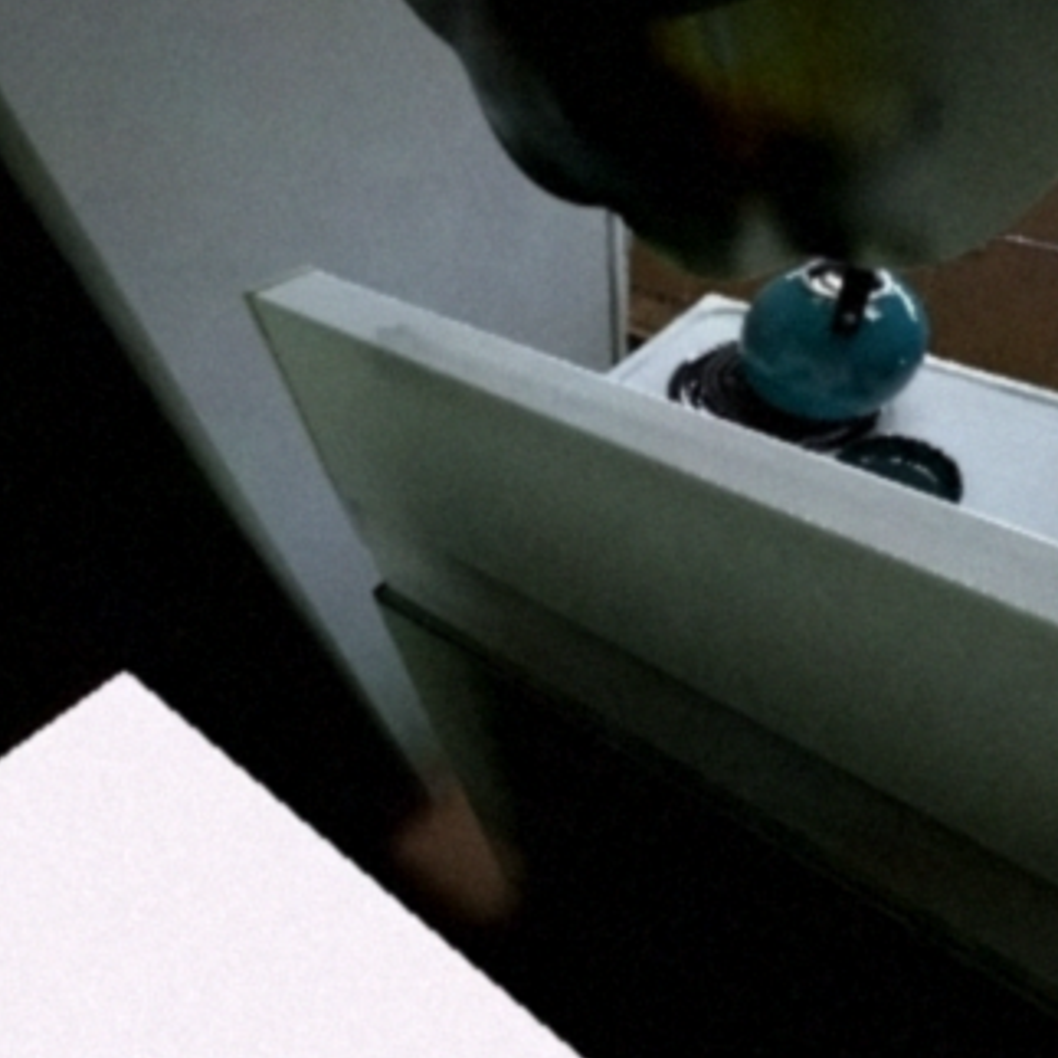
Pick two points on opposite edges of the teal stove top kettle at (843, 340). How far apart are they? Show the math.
Physical span ≈ 18.8 cm
Opposite edges: (740, 340), (926, 340)
Span in pixels = 926 - 740 = 186 px
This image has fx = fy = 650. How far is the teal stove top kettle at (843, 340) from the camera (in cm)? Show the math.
Distance = focal length × physical span / span in pixels = 650 × 18.8 / 186 = 65.7 cm
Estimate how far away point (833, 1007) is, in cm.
63.1
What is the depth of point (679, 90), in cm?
12.2
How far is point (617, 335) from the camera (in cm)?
116.0
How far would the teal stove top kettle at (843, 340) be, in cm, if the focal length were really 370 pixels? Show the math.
Distance = focal length × physical span / span in pixels = 370 × 18.8 / 186 = 37.4 cm
